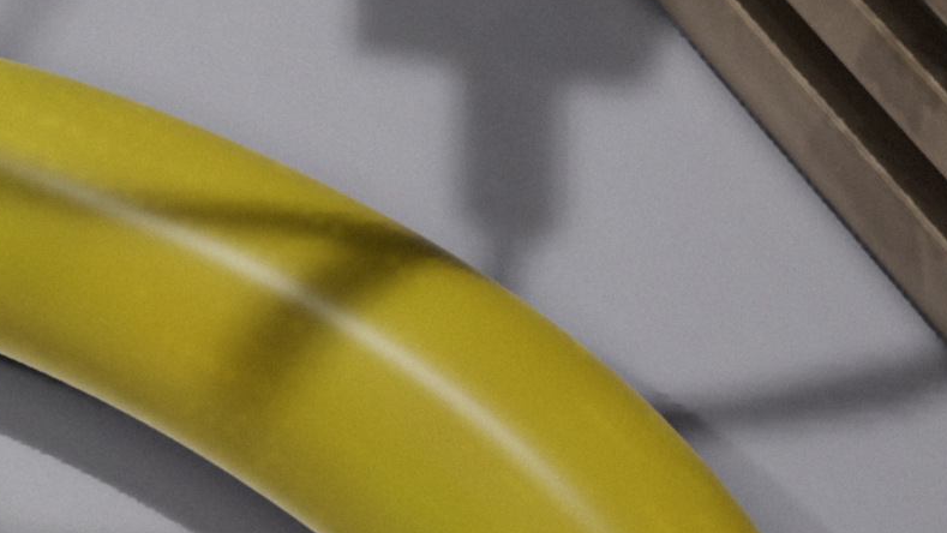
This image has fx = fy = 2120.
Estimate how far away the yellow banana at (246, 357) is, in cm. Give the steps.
True size ≈ 3.4 cm
Edges: (192, 449), (344, 193)
Size in pixels = √((344 − 192)² + (449 − 193)²) = 298 px
Distance from the camera = focal length × true size / size in pixels = 2120 × 3.4 / 298 = 24.2 cm
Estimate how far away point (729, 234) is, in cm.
29.0
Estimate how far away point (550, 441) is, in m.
0.226
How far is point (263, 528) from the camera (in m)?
0.258
